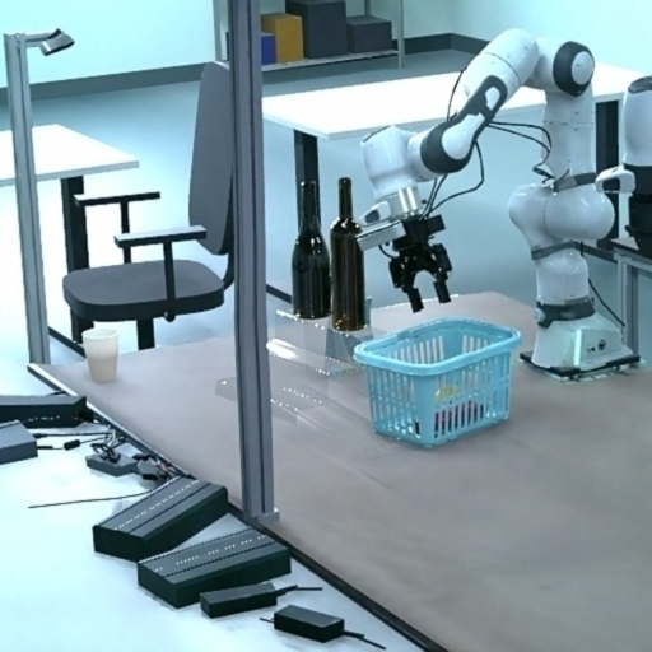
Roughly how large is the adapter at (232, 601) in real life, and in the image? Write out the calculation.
True span ≈ 12.7 cm
Opposite edges: (200, 607), (276, 594)
Span in the image = √((276 − 200)² + (607 − 594)²) = 77 px
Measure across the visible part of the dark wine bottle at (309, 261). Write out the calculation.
True span ≈ 29.8 cm
Opposite edges: (307, 181), (312, 319)
Span in the image = √((312 − 307)² + (319 − 181)²) = 138 px
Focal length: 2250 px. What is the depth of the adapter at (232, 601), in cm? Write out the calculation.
Distance from the camera = focal length × true span / span in the image = 2250 × 12.7 / 77 = 371.1 cm
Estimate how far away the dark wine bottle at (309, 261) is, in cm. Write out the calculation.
Distance from the camera = focal length × true span / span in the image = 2250 × 29.8 / 138 = 485.9 cm
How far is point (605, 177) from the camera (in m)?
3.608
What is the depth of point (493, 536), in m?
3.987
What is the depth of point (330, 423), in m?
4.633
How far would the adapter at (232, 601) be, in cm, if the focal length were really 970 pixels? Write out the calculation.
Distance from the camera = focal length × true span / span in the image = 970 × 12.7 / 77 = 160.0 cm
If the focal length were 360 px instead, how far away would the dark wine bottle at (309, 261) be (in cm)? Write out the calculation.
Distance from the camera = focal length × true span / span in the image = 360 × 29.8 / 138 = 77.7 cm
